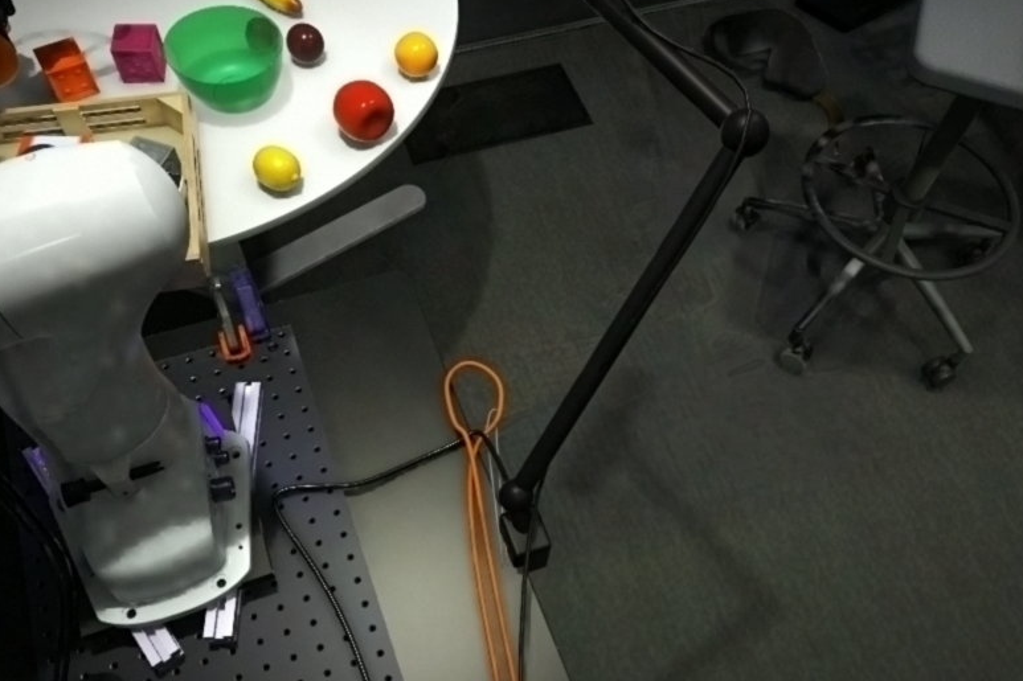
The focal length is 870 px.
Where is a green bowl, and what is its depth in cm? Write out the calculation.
Location: (228, 50)
Endpoints: (165, 59), (281, 59)
Apparent size = 281 - 165 = 116 px
Real size: about 14.8 cm
Distance = focal length * real size / apparent size = 870 * 14.8 / 116 = 111.0 cm
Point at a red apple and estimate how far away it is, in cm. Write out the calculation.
Location: (360, 115)
Endpoints: (342, 130), (383, 89)
Apparent size = sqrt((383 - 342)^2 + (130 - 89)^2) = 58 px
Real size: about 7.8 cm
Distance = focal length * real size / apparent size = 870 * 7.8 / 58 = 117.0 cm
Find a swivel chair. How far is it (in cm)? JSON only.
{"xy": [1001, 37], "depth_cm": 141.8}
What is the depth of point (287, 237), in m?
2.031
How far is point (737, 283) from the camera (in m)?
2.071
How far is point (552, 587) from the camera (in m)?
1.673
